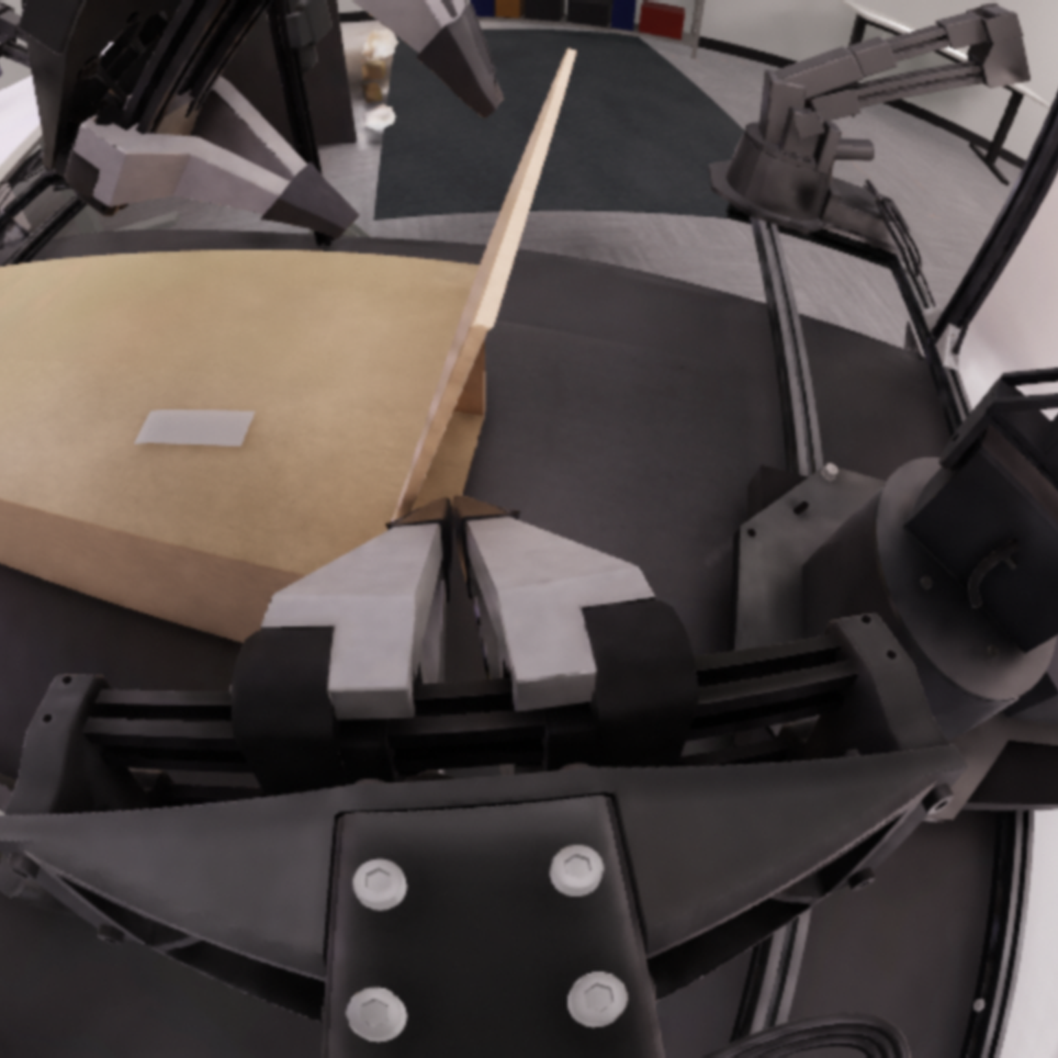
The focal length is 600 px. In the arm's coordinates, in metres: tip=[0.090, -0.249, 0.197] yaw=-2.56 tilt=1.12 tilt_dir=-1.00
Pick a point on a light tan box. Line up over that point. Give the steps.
Light tan box: at (322, 467)
Where the gripper would land: (466, 675)
Offset right in the image ≈ -0.049 m
Offset up in the image ≈ 0.049 m
Image right, in the arm's axes = (cos(yaw), sin(yaw)) = (cos(-2.56), sin(-2.56)) = (-0.836, -0.549)
Image up, in the arm's axes = (-sin(yaw), cos(yaw)) = (0.549, -0.836)
Move = offset right * image right + offset up * image up = -0.049 * (-0.836, -0.549) + 0.049 * (0.549, -0.836) = (0.068, -0.014) m
Goal = tip + move = (0.090, -0.249) + (0.068, -0.014) = (0.158, -0.263) m
Distance to move = sqrt(0.068^2 + (-0.014)^2) = 0.069 m
Lined up before the move (within 0.02 m)? 0.069 >= 0.02, so no
